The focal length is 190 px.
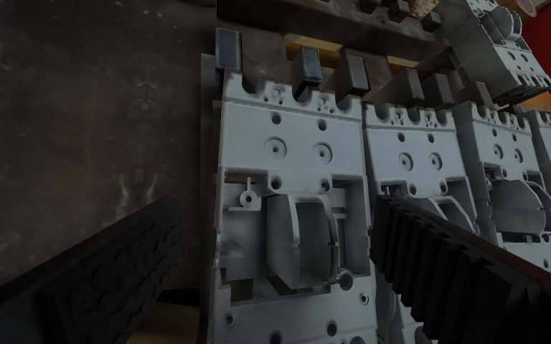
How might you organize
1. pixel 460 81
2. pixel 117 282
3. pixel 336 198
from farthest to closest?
pixel 460 81 → pixel 336 198 → pixel 117 282

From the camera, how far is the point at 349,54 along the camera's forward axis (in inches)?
8.56

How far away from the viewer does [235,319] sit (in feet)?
0.235

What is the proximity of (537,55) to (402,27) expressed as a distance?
587mm

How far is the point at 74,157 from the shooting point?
0.152m

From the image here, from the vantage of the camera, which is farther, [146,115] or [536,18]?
[536,18]

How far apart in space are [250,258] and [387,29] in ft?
0.843

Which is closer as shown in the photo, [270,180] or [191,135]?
[270,180]

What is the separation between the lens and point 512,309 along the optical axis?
2.9cm

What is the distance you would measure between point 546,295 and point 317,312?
7.1cm

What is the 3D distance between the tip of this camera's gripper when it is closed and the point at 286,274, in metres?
0.023

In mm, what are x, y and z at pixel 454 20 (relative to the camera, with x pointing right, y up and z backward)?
(198, 168, -213)

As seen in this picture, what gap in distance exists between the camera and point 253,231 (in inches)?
4.16

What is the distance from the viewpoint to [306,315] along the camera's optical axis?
0.259 feet

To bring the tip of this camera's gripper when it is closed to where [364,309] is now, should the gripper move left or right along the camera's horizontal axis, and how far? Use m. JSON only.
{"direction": "right", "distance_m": 0.038}

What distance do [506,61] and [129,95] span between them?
0.355 metres

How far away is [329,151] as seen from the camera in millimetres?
100

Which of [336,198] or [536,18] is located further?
[536,18]

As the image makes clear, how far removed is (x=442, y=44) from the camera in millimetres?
229

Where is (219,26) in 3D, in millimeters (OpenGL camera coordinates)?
(-51, 132, -175)

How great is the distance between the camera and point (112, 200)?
0.498ft

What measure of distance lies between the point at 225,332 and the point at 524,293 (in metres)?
0.079

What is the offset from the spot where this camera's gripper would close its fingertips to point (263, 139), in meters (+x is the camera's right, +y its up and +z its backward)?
(-0.007, 0.034, -0.021)

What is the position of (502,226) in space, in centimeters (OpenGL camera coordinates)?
(16.2, -3.9, -13.8)

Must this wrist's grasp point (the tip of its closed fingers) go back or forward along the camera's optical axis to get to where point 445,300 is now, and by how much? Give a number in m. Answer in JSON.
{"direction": "back", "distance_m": 0.028}

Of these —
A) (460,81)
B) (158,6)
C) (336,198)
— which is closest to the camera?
(336,198)
